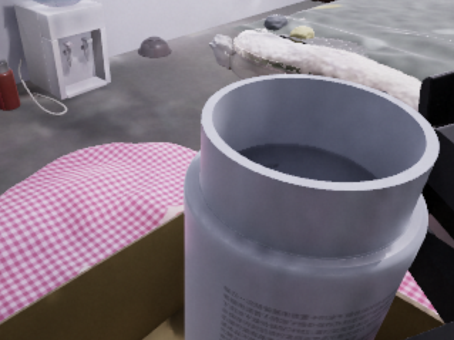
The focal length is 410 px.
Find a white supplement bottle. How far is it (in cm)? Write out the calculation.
Location: (276, 279)
Opposite edges: (185, 225), (428, 225)
Span in pixels = 428 - 185 = 243 px
True span ≈ 4.6 cm
Distance from the camera = focal length · true span / span in pixels = 410 · 4.6 / 243 = 7.8 cm
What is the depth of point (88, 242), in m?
0.414
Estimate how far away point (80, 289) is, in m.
0.254
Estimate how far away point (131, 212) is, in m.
0.447
